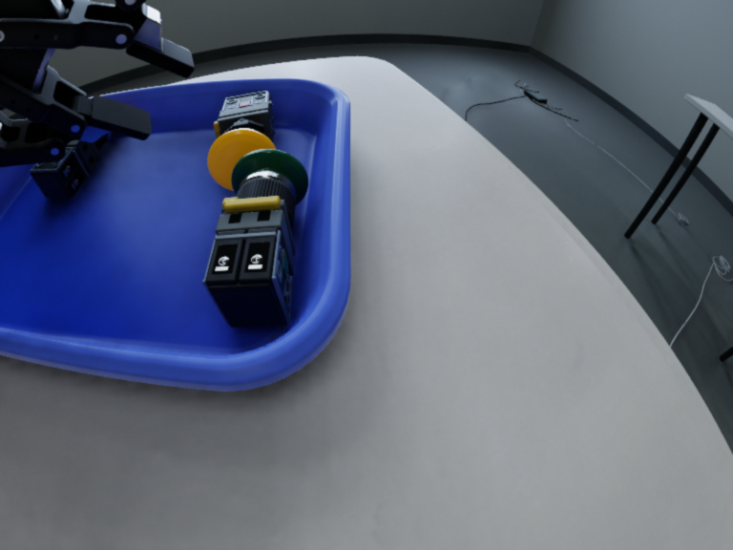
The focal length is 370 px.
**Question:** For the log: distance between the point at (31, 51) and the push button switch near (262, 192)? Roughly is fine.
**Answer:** 13cm.

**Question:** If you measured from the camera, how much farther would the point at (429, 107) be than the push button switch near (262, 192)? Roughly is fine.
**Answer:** 15cm.

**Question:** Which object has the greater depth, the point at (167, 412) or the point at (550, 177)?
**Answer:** The point at (550, 177).

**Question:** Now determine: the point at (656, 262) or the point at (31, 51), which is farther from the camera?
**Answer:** The point at (656, 262).

